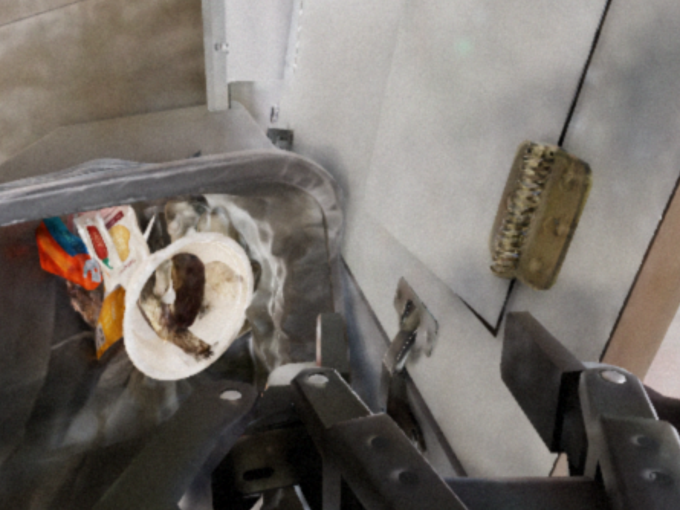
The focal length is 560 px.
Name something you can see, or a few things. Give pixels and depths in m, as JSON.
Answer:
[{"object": "white bowl", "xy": [217, 318], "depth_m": 0.607}, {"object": "brown food waste", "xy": [167, 289], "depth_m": 0.534}, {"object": "sachet", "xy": [130, 251], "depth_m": 0.561}]

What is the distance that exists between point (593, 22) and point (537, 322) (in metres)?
0.112

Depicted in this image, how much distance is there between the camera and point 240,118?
72.2 cm

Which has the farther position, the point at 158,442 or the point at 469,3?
the point at 469,3

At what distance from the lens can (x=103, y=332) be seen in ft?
2.021

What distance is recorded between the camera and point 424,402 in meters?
0.300

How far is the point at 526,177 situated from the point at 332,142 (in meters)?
0.330

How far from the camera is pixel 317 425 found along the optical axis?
10.5 cm

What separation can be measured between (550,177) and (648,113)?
0.042m

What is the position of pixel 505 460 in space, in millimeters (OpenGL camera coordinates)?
(65, -81, -229)

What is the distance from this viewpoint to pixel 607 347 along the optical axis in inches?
7.23

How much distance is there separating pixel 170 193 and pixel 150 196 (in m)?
0.015

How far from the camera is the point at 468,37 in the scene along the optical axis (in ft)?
0.879

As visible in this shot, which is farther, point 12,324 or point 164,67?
point 164,67

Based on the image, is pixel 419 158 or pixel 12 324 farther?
pixel 12 324

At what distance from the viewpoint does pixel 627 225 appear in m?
0.180

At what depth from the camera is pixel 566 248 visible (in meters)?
0.204

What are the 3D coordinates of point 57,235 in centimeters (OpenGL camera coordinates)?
(-30.0, 2.0, -57.7)
